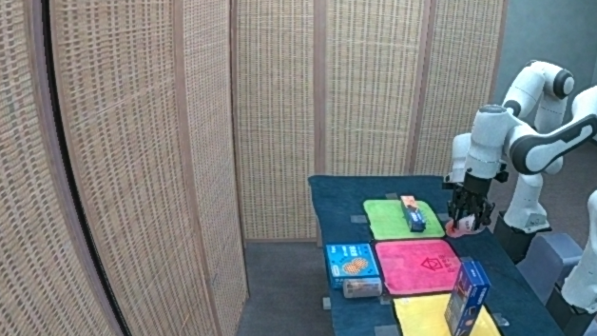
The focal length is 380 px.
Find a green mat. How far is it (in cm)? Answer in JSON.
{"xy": [389, 217], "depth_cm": 155.3}
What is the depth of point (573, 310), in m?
1.07
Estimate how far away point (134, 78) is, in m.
0.75
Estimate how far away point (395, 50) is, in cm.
191.1
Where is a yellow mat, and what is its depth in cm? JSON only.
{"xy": [430, 319], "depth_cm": 105.0}
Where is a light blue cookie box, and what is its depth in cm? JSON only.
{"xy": [347, 263], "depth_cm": 119.6}
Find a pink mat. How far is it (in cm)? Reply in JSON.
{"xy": [427, 262], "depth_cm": 129.9}
